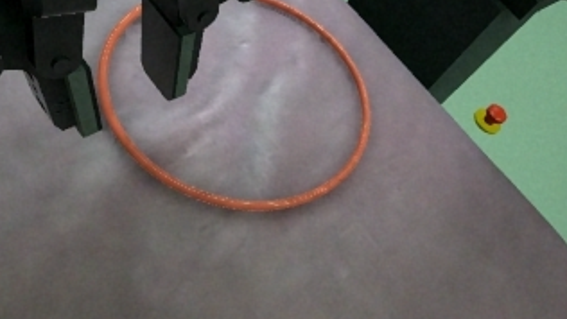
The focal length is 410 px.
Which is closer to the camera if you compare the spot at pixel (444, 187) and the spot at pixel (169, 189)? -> spot at pixel (169, 189)
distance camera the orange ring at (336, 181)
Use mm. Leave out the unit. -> 207
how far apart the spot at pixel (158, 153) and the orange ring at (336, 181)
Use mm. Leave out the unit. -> 87
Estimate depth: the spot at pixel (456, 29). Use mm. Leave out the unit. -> 386
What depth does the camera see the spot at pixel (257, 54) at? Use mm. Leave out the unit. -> 240
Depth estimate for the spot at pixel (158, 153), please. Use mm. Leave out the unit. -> 193
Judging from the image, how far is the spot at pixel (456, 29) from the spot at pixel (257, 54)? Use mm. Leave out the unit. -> 239
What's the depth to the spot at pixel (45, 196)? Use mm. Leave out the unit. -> 170
